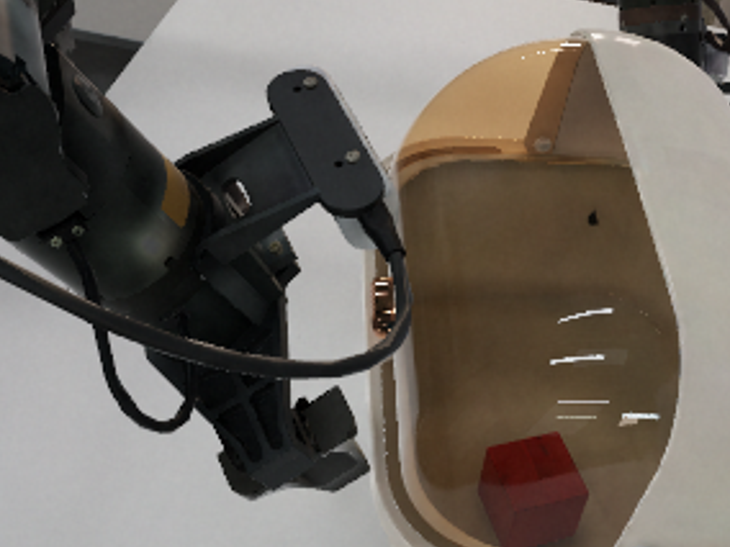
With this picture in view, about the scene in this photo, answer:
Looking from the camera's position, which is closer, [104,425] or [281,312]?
[281,312]

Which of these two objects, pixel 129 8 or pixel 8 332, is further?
pixel 129 8

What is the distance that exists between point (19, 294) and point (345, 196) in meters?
0.470

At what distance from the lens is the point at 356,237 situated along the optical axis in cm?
38.7

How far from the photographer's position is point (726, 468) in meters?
0.427

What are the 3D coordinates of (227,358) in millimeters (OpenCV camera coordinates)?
(-34, 22, 262)

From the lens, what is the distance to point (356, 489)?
66.1cm

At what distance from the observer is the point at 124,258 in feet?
1.159

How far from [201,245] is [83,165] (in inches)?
2.30

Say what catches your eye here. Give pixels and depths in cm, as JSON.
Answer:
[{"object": "cream box", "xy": [595, 440], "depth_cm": 42.4}]

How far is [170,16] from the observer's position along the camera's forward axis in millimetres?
1051

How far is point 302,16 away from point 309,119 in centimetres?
69.8

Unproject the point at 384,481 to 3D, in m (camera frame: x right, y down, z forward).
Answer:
(0.009, 0.103, 0.504)

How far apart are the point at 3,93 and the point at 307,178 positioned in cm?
11.9

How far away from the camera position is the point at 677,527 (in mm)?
454

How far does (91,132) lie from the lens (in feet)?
1.074

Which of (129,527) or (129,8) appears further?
(129,8)

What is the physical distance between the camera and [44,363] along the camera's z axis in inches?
28.63
